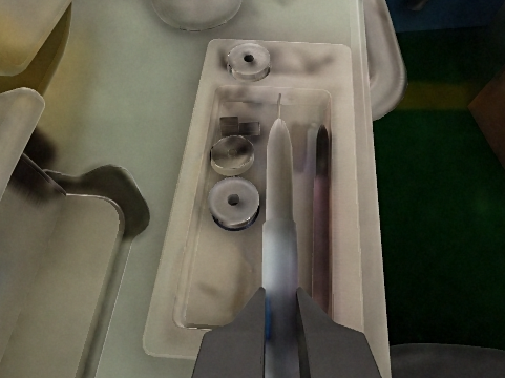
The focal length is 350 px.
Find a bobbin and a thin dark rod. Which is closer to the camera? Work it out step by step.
Bobbin: pixel (256, 60), depth ≈ 21.0 cm
Thin dark rod: pixel (318, 253), depth ≈ 16.5 cm
Comparison: 16.5 < 21.0
Closer: thin dark rod
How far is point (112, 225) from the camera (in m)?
0.170
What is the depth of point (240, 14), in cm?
24.1
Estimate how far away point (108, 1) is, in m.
0.248
